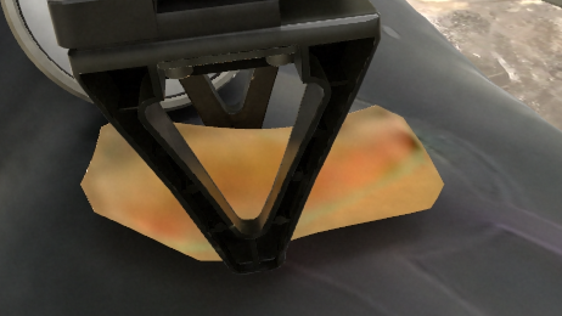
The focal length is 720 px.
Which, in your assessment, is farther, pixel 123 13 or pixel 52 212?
pixel 52 212

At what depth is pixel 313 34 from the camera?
142 mm

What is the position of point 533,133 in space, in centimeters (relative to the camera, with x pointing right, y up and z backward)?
(10.0, 1.0, -28.6)

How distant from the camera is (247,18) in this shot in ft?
0.456

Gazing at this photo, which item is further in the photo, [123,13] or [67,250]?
[67,250]

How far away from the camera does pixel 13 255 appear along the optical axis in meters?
0.212

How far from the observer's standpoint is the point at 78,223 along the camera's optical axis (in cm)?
22.6

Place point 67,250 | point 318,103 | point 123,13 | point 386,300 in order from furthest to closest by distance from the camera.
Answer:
point 67,250 > point 386,300 > point 318,103 > point 123,13

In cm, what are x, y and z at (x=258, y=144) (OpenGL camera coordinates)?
(-0.7, 0.4, -21.7)

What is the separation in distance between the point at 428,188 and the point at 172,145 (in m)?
0.079

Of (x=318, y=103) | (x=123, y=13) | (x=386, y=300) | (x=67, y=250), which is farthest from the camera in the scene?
(x=67, y=250)

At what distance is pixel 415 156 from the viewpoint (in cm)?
21.0

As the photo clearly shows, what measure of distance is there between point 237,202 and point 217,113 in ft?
0.179

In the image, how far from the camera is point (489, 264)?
0.202m

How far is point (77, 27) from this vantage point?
5.33 inches

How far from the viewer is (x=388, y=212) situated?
7.88 inches

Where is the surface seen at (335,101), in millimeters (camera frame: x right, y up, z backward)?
(12, 13, -164)

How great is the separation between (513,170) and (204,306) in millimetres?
128

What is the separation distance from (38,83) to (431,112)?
17.3 centimetres

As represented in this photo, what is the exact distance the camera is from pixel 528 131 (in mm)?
286

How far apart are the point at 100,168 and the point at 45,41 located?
7.2 cm

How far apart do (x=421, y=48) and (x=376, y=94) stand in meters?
0.062

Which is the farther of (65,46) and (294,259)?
(294,259)
